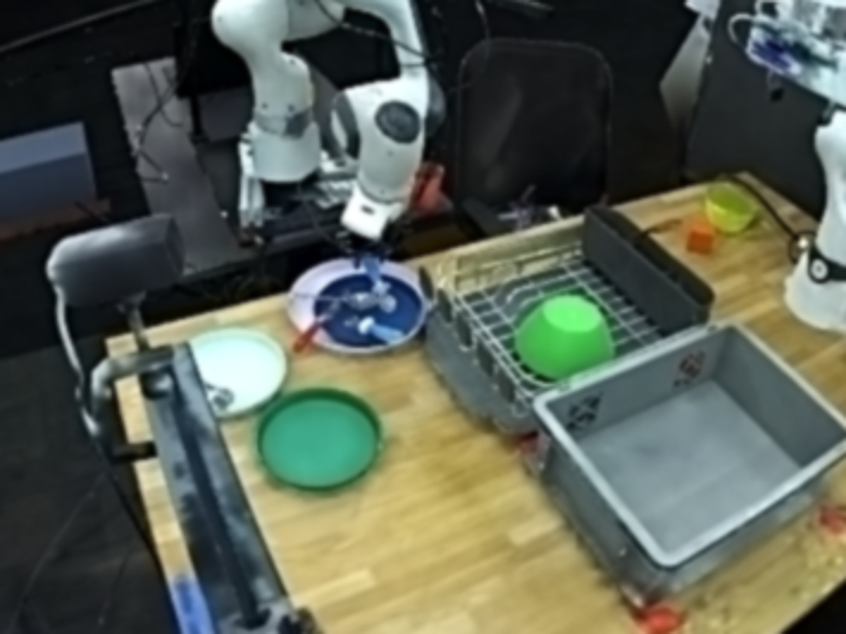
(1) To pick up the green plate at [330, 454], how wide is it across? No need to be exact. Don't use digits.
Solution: nineteen centimetres
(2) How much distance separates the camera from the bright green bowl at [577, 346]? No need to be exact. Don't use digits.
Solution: one hundred two centimetres
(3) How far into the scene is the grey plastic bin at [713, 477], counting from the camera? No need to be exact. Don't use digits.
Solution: ninety-five centimetres
